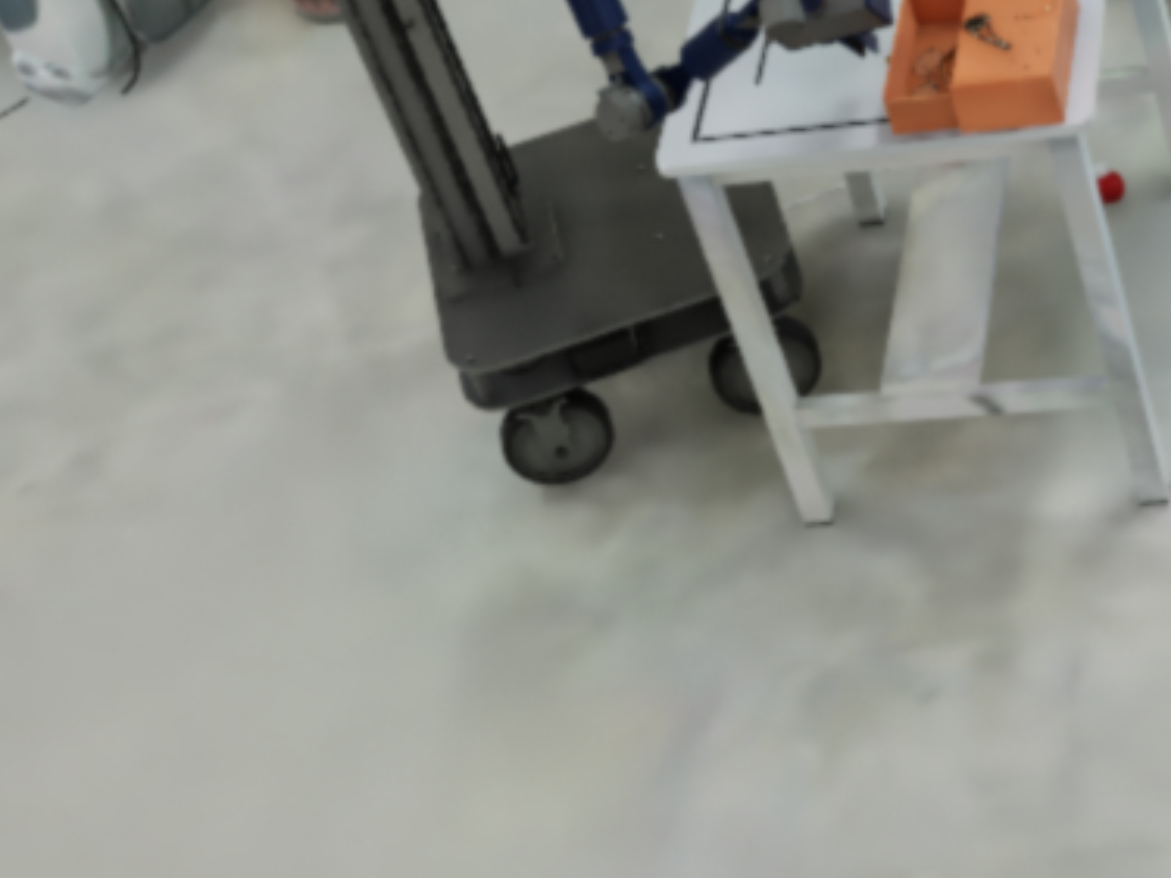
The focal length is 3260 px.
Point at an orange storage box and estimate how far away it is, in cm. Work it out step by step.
Location: (966, 104)
Opposite edges: (886, 59), (1074, 41)
Size in the image = sqrt((1074 - 886)^2 + (59 - 41)^2) = 189 px
Real size ≈ 25.6 cm
Distance = focal length * real size / size in the image = 3260 * 25.6 / 189 = 441.6 cm
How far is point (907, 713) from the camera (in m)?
4.699
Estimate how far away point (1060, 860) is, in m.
4.444
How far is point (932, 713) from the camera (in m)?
4.688
